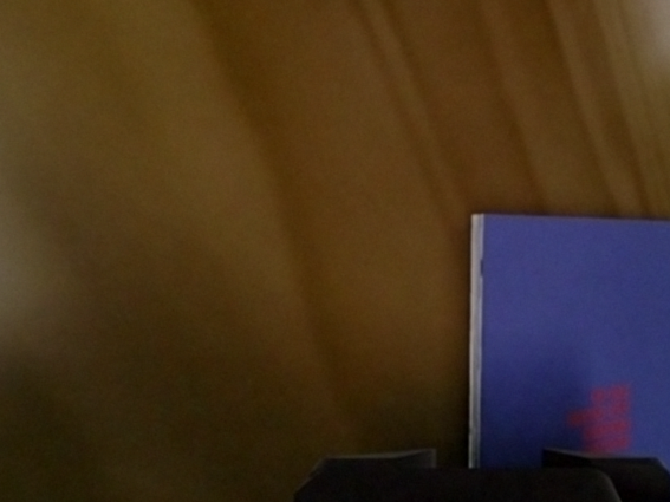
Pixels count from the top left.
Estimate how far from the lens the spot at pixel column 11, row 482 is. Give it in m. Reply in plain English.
Along the camera's viewing axis, the spot at pixel column 11, row 482 is 0.200 metres out.
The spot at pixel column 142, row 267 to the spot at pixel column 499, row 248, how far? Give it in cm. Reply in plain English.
Measured point to point, the spot at pixel column 142, row 267 and the spot at pixel column 499, row 248 are 13.7 centimetres apart.
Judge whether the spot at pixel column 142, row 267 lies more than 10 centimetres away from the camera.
Yes
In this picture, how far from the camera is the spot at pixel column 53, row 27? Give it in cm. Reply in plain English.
Seen from the camera, the spot at pixel column 53, row 27 lies at a depth of 19.7 centimetres.
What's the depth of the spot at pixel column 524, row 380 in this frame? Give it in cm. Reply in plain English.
In camera coordinates, the spot at pixel column 524, row 380 has a depth of 23.0 centimetres.
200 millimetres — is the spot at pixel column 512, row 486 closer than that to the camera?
Yes
